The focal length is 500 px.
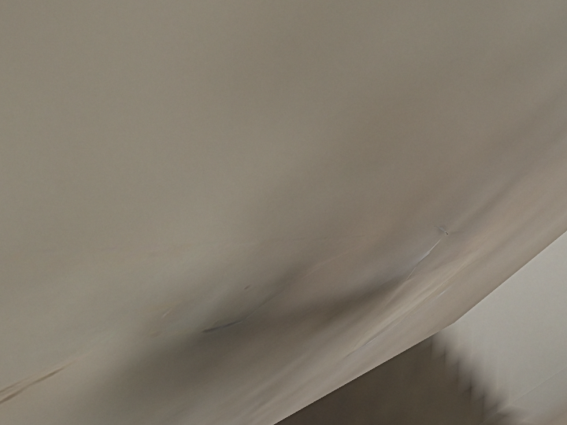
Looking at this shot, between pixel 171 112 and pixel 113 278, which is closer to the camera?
pixel 171 112

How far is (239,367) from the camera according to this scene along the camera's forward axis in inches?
32.77

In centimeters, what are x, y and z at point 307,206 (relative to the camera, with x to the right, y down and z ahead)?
(2.4, -0.6, 50.9)

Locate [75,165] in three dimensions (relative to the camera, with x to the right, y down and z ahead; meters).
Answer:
(-0.116, -0.026, 0.274)

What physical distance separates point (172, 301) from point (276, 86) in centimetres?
24.6

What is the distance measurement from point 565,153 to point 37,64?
115.7cm

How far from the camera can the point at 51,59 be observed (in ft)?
0.723

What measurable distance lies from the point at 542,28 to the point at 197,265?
421 millimetres

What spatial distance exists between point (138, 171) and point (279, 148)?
12.3cm

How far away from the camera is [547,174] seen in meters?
1.194

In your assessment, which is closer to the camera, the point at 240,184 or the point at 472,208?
the point at 240,184

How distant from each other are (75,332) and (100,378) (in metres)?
0.130

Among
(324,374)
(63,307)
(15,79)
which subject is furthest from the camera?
(324,374)

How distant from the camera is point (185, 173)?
34.3 cm

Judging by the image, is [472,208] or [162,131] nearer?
[162,131]

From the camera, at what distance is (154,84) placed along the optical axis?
26.9 cm

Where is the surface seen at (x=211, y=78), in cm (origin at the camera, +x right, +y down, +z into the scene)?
(-4.2, -7.7, 29.2)

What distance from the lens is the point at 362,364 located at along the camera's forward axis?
195.8cm

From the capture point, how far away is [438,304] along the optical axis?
1907 mm

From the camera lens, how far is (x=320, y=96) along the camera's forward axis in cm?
37.7

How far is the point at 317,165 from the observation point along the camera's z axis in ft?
1.497

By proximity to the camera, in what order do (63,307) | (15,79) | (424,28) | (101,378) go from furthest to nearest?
(101,378) → (424,28) → (63,307) → (15,79)
